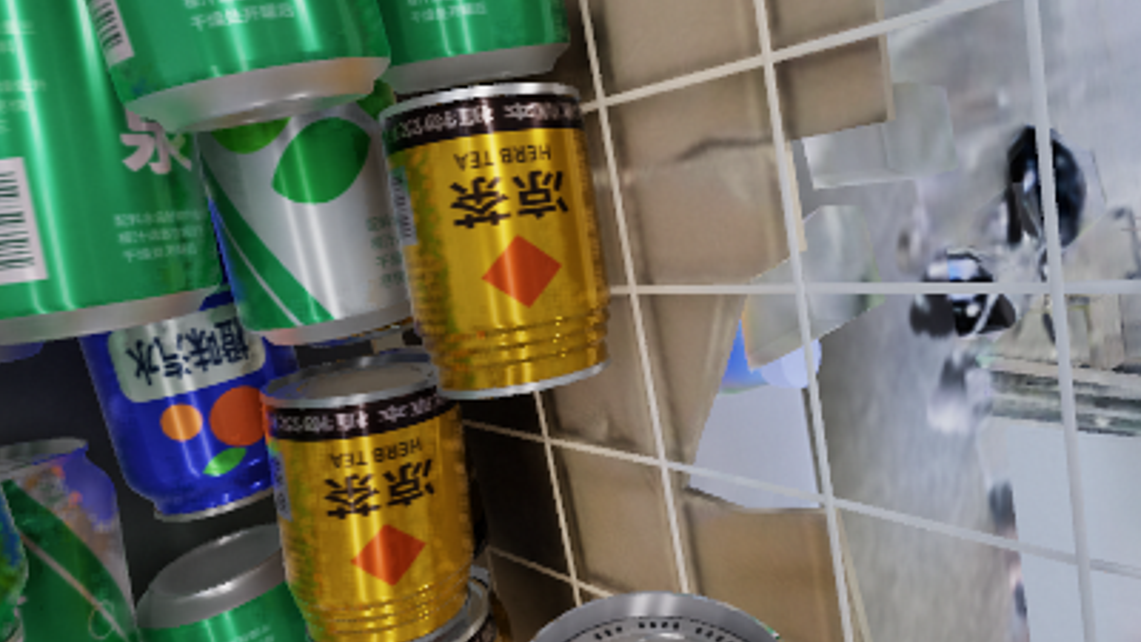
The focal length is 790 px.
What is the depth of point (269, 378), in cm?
28.7
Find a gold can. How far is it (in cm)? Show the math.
Position in the image: (483, 195)
Edges: (476, 87), (524, 393)
Size in the image = √((524 − 476)² + (393 − 87)²) = 310 px
Actual size ≈ 9.1 cm
Depth = focal length × actual size ÷ size in the image = 790 × 9.1 ÷ 310 = 23.2 cm
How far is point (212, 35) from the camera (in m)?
0.174
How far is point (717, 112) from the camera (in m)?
0.232
